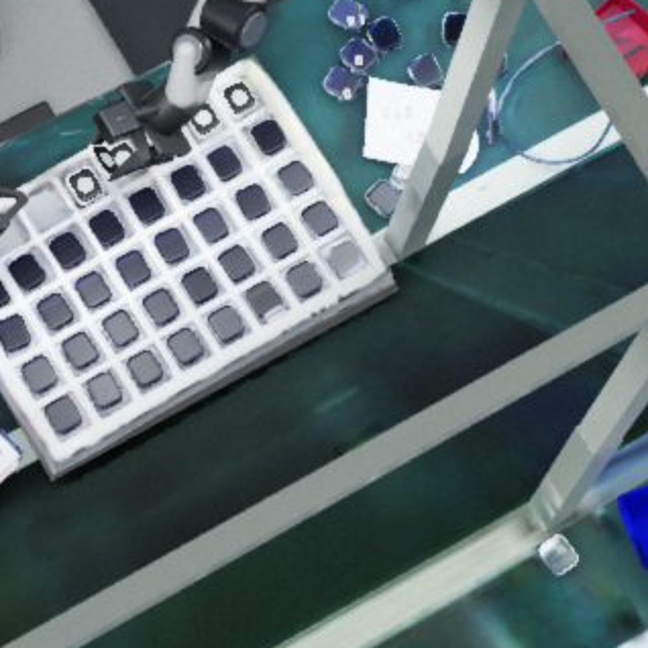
Operator: Depth estimate for the white watch tray seen at (37, 219), please.
Robot: about 406 centimetres
Operator: Quick one: depth of the spot at (410, 392)?
Robot: about 408 centimetres
Operator: Compute the depth of the spot at (538, 278) in camera coordinates.
Robot: about 414 centimetres
Operator: Estimate the camera's range to the spot at (272, 119).
Robot: about 411 centimetres
